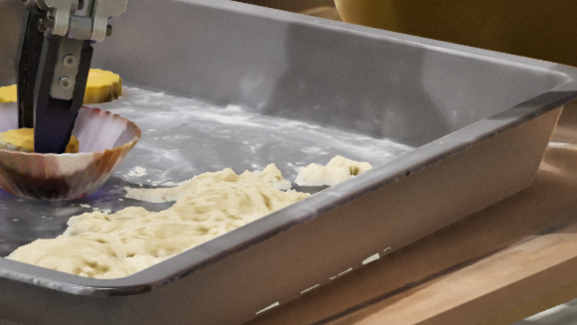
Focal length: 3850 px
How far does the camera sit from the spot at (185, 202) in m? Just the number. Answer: 1.67
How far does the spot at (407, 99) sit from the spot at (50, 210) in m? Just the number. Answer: 0.22
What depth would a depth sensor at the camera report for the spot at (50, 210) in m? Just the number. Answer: 1.68
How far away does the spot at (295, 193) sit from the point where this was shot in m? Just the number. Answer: 1.69
